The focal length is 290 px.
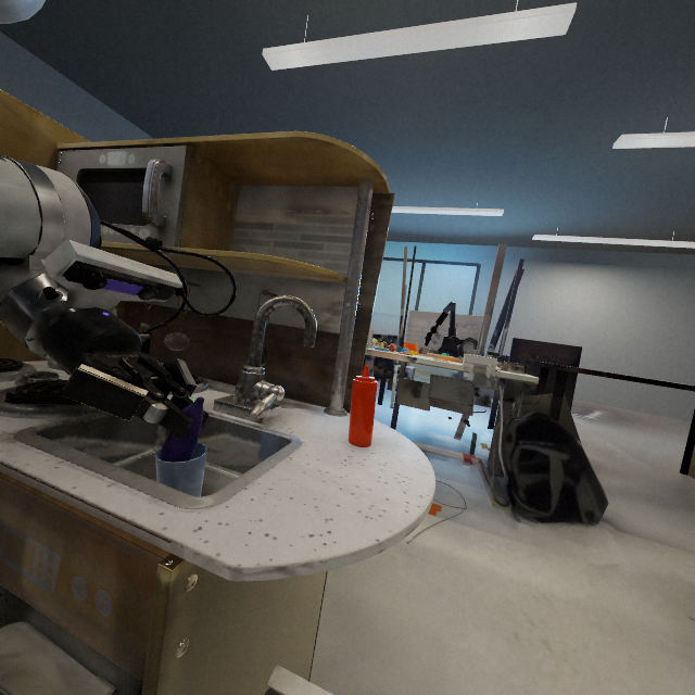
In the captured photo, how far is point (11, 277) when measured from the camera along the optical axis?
30.6 cm

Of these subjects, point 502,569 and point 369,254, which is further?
point 502,569

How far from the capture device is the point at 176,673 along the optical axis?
20.4cm

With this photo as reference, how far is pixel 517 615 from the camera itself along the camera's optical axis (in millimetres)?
827

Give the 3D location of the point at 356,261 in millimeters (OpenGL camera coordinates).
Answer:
(16, 149, -508)

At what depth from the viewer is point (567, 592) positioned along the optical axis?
0.938 metres

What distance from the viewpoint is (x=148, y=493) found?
0.236 metres

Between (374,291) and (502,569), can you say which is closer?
(374,291)

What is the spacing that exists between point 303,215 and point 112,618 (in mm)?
569

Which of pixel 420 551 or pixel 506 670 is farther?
pixel 420 551

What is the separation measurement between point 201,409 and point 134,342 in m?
0.123

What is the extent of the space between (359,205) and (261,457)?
42.6 cm

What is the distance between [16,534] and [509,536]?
56.96 inches

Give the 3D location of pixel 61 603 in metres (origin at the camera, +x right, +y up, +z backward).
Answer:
(-0.217, -0.194, -0.223)

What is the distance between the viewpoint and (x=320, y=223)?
0.548 metres

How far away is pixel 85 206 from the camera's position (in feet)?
1.069

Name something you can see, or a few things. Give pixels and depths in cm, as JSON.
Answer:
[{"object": "faucet handle", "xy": [258, 408], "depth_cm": 40.3}, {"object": "red squeeze bottle", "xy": [368, 392], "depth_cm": 39.8}, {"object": "purple eggplant", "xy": [171, 454], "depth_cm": 29.8}]

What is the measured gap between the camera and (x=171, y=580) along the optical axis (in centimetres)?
18.4
